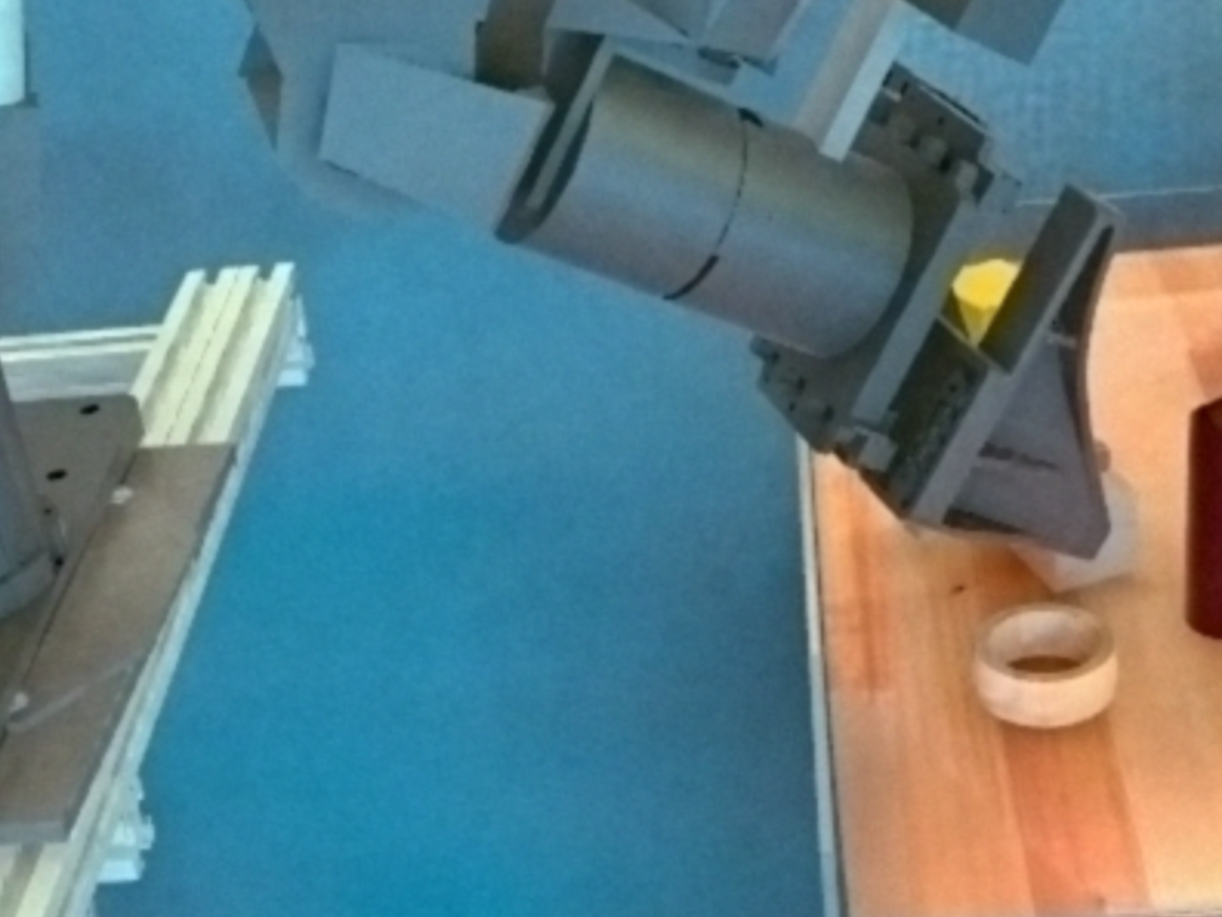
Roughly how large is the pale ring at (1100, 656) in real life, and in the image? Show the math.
True span ≈ 4.0 cm
Edge pixels: (972, 663), (1116, 663)
Span in pixels = 1116 − 972 = 144 px
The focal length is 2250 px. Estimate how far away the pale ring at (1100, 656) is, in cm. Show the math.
Distance = focal length × true span / span in pixels = 2250 × 4.0 / 144 = 62.5 cm
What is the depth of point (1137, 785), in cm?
61.3
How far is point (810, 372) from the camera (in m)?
0.646
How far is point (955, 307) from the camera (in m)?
0.707
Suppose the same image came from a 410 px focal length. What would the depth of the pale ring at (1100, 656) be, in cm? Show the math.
Distance = focal length × true span / span in pixels = 410 × 4.0 / 144 = 11.4 cm
